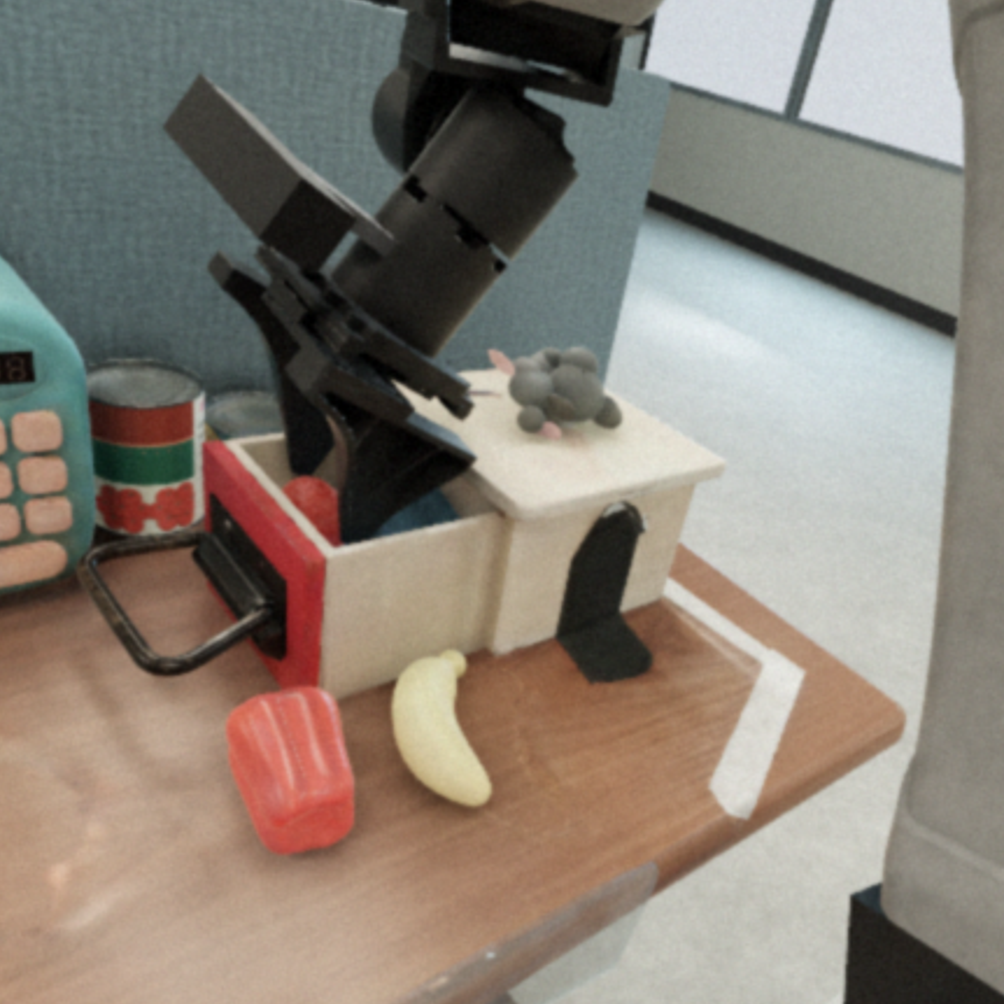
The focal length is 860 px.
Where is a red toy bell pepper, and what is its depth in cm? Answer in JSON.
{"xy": [301, 760], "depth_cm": 33.3}
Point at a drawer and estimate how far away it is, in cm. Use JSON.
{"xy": [266, 571], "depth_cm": 39.3}
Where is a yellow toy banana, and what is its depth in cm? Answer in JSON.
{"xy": [453, 762], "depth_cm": 37.2}
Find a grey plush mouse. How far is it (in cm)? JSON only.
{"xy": [548, 385], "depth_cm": 47.6}
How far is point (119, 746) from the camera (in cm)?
36.7
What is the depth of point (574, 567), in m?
0.47
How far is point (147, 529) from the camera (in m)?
0.49
